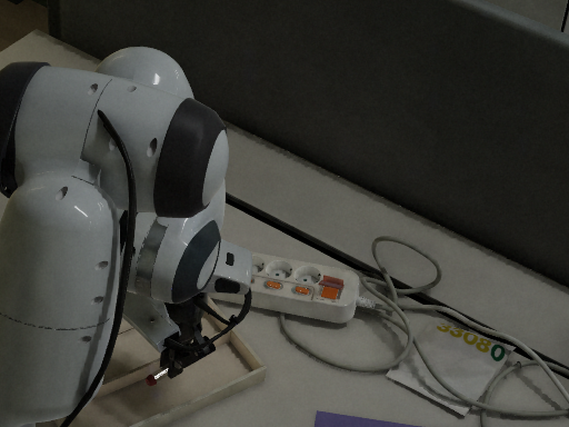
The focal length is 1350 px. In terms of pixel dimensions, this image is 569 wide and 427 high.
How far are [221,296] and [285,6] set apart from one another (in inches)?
18.08

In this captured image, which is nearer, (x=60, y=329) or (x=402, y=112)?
(x=60, y=329)

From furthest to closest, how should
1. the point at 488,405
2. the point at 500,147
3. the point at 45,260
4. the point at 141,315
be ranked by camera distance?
the point at 500,147 > the point at 488,405 > the point at 141,315 > the point at 45,260

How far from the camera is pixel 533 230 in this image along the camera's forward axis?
2.00 m

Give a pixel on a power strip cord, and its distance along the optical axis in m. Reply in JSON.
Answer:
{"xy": [410, 338], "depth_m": 1.862}

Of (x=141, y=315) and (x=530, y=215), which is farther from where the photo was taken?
(x=530, y=215)

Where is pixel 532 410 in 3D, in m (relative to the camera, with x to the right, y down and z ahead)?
(0.338, 0.268, 1.833)

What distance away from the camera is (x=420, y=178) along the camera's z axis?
2.08 meters

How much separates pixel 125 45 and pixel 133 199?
1.27m

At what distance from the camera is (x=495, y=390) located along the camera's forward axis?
185.5 cm

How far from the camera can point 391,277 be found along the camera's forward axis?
2.01m

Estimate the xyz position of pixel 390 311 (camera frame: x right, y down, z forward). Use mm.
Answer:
(152, 141, 1930)

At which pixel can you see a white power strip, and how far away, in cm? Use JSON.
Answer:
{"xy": [321, 299], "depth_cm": 189.6}

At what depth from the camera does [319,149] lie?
2.17 m

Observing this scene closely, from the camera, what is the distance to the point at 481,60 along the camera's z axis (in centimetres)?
189.2

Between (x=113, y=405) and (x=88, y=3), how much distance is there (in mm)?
817

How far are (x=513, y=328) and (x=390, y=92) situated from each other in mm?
394

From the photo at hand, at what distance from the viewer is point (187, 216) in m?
1.14

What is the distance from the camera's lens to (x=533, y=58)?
1.84 metres
